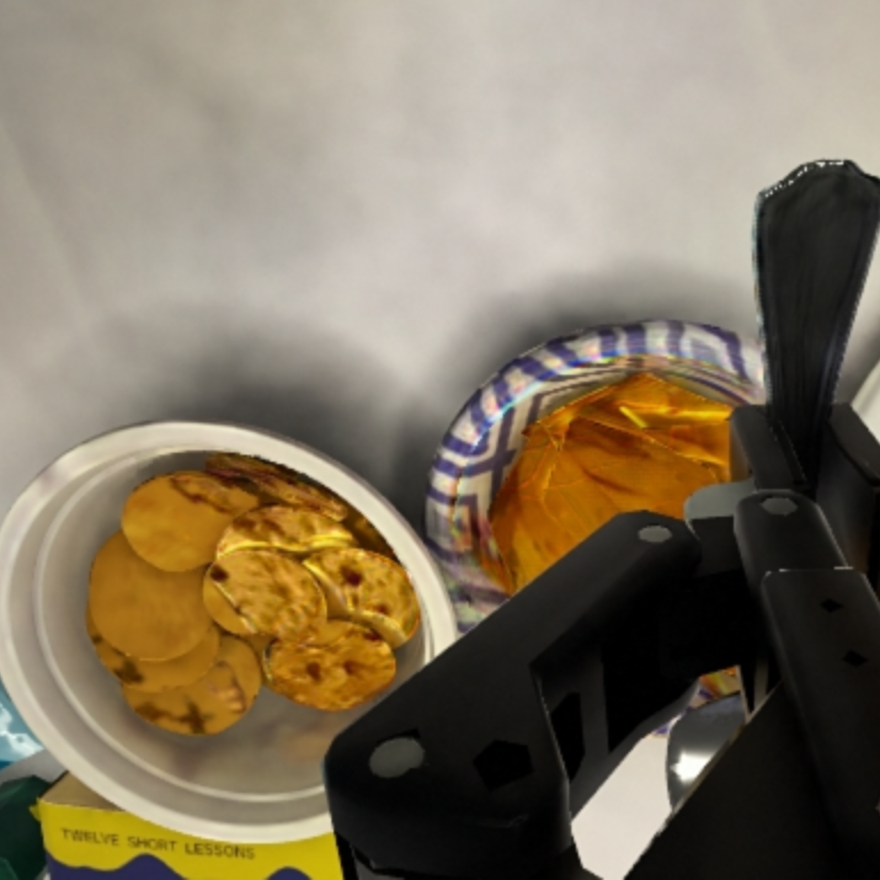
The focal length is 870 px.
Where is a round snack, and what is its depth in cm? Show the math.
Position in the image: (286, 584)
Opposite edges: (203, 582), (328, 605)
Size in the image = √((328 − 203)² + (605 − 582)²) = 127 px
Actual size ≈ 4.4 cm
Depth = focal length × actual size ÷ size in the image = 870 × 4.4 ÷ 127 = 30.1 cm
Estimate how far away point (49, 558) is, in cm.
28.5
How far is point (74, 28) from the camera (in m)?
0.283
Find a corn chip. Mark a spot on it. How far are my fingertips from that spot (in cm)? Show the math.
Where the fingertips would meet: pixel (787, 449), depth ≈ 16.7 cm
Corn chip: pixel (632, 398), depth ≈ 29.2 cm
Ahead = object depth − fingertip depth = 29.2 − 16.7 = 12.5 cm
Right of the fingertips ≈ -2.0 cm
Down from the fingertips ≈ -1.3 cm
Straight-line distance = √(ahead² + right² + down²) = √(12.5² + (-2.0)² + (-1.3)²) = 12.7 cm
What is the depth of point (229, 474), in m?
0.289
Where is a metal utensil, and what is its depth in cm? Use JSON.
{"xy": [801, 229], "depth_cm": 13.5}
